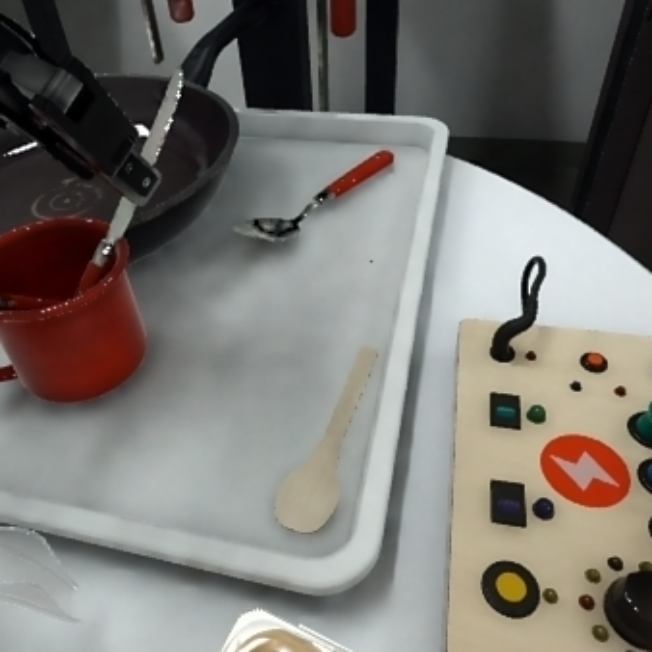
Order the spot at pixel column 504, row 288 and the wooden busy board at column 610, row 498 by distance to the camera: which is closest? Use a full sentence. When the spot at pixel column 504, row 288 and the wooden busy board at column 610, row 498 are compared by distance to the camera, the closer is the wooden busy board at column 610, row 498.
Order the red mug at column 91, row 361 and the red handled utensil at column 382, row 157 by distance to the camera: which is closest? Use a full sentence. When the red mug at column 91, row 361 and the red handled utensil at column 382, row 157 are compared by distance to the camera, the closer is the red mug.
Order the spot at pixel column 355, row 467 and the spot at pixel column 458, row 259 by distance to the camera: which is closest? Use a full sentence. When the spot at pixel column 355, row 467 and the spot at pixel column 458, row 259 are compared by distance to the camera, the closer is the spot at pixel column 355, row 467.
